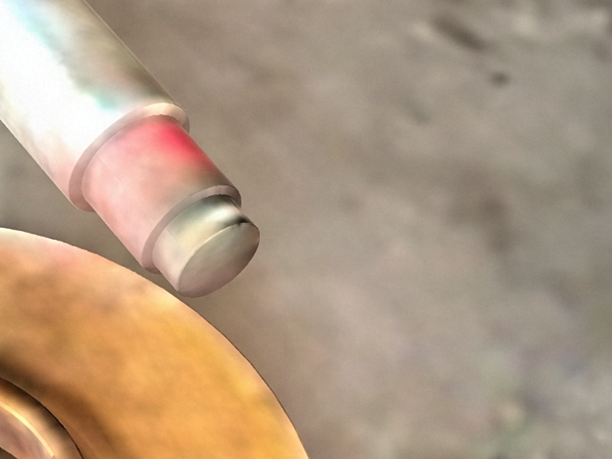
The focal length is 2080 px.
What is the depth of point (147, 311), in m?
0.479
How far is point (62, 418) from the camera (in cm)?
45.7
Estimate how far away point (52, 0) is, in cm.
50.8
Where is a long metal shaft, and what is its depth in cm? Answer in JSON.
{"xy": [127, 122], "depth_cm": 49.0}
